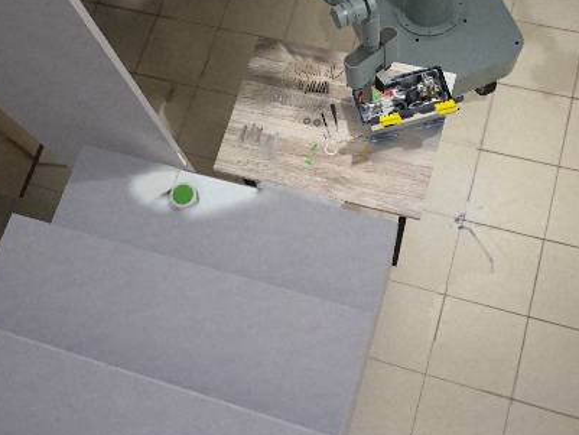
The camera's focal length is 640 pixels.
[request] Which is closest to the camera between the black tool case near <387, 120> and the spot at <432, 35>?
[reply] the black tool case near <387, 120>
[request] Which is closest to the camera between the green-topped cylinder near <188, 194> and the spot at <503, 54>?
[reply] the green-topped cylinder near <188, 194>
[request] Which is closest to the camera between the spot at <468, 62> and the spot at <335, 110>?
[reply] the spot at <335, 110>
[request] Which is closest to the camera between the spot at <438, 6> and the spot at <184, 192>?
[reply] the spot at <184, 192>
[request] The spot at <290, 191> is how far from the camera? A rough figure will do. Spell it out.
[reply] one hundred seventy-seven centimetres
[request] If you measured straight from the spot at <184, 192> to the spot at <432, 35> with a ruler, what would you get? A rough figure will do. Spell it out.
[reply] one hundred eighteen centimetres
